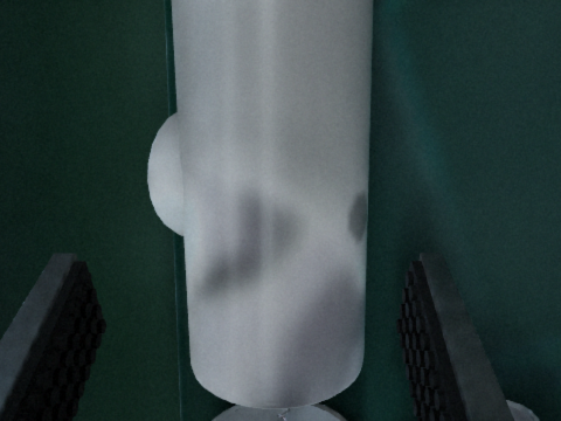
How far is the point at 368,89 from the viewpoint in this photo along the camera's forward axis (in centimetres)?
11.7

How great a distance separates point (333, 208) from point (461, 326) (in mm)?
35

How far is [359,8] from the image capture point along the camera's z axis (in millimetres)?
108

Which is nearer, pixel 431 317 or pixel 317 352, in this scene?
pixel 431 317

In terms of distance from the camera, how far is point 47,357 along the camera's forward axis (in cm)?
9.1

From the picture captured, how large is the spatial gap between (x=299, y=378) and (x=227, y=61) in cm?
6.9

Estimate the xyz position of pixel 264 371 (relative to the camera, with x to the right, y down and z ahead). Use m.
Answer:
(-0.003, 0.035, 0.117)

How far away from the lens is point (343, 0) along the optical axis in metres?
0.104

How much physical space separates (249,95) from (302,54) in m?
0.013

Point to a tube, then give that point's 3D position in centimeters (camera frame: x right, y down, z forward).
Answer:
(285, 255), at (0.1, 0.9, 11.1)

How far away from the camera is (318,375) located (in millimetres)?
119

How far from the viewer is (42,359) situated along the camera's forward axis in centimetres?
9.0

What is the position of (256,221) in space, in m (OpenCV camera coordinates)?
(-0.005, 0.002, 0.109)

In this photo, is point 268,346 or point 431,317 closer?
point 431,317

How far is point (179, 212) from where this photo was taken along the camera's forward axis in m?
0.126

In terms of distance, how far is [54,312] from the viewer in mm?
97

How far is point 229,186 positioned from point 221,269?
0.061 ft

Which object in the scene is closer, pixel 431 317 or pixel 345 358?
pixel 431 317
